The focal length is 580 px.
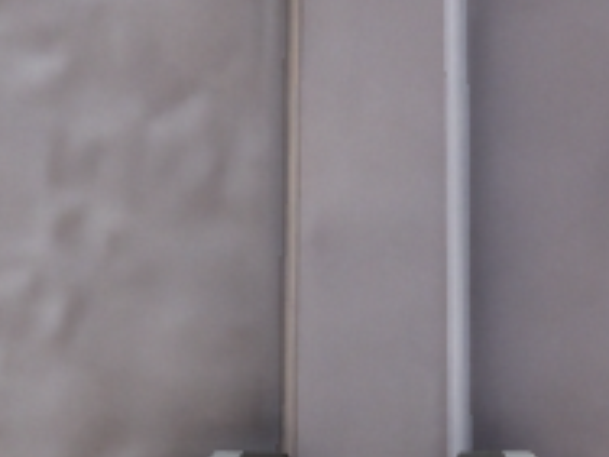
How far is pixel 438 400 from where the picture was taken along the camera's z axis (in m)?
0.094

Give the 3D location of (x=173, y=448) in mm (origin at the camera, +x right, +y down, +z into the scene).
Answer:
(-23, 41, 113)

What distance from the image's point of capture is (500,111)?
10.8 centimetres

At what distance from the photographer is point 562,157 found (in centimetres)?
10.6

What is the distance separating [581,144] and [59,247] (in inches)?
4.04

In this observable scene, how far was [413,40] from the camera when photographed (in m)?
0.098

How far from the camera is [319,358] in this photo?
0.319ft

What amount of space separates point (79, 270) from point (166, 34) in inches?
1.93

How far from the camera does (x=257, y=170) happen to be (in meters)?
0.115

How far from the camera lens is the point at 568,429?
102 mm

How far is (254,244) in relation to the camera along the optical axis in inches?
4.47

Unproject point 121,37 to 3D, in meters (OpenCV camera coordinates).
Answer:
(-0.035, -0.038, 0.120)

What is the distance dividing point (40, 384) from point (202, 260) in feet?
0.124

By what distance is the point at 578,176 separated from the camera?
10.5 cm

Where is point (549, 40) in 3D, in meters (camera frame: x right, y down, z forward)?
(0.049, -0.037, 0.107)
